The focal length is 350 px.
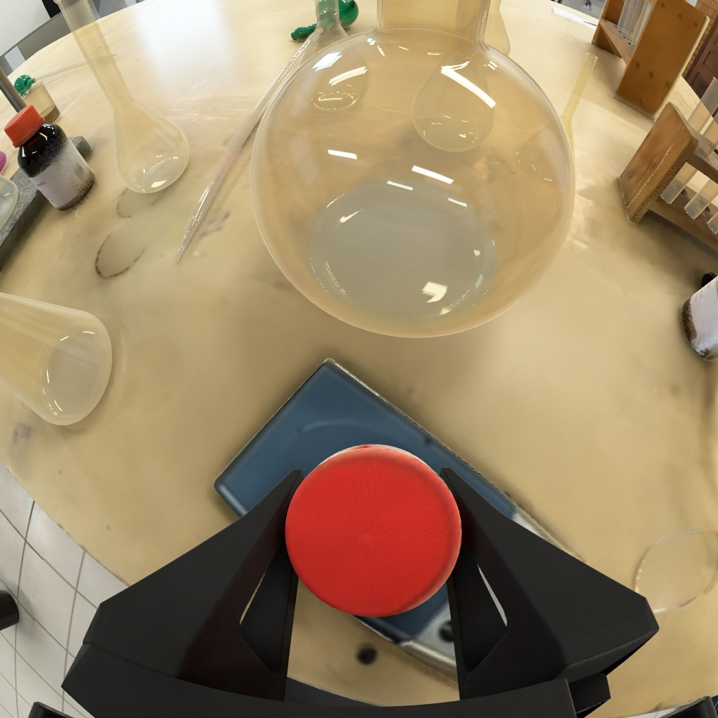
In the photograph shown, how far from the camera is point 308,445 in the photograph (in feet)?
0.438

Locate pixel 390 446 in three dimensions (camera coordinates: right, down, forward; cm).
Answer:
(0.9, 2.4, 9.6)

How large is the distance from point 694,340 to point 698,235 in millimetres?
90

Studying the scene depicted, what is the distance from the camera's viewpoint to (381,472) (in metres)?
0.073

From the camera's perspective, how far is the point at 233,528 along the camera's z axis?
0.067 m

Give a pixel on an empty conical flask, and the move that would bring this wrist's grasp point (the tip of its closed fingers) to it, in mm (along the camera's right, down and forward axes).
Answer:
(35, 348), offset (-147, -44, 2)

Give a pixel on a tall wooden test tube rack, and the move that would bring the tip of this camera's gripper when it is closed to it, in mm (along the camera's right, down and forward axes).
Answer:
[648, 96], offset (334, -347, 122)

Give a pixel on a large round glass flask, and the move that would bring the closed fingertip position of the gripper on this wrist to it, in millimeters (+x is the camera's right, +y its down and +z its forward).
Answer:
(420, 123), offset (10, -95, -39)

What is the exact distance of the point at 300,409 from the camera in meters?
0.138

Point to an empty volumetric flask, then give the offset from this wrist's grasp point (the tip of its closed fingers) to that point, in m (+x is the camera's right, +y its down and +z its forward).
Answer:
(136,139), offset (-0.146, -0.180, 0.055)

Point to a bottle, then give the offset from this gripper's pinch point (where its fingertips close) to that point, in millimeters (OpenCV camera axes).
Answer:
[64, 190], offset (-242, -176, 84)

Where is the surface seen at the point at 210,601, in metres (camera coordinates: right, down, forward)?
(-0.023, 0.038, 0.043)

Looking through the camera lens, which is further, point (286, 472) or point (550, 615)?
point (286, 472)

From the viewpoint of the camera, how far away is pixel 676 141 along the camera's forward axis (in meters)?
0.127

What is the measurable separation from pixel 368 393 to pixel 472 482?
55 mm

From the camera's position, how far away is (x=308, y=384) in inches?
5.58

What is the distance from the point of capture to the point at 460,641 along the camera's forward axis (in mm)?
71

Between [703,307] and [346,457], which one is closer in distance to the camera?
[346,457]

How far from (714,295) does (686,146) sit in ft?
0.300

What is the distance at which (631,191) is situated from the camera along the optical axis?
0.188 metres

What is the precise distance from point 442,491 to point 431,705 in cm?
4.7

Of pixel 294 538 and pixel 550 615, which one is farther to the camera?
pixel 294 538
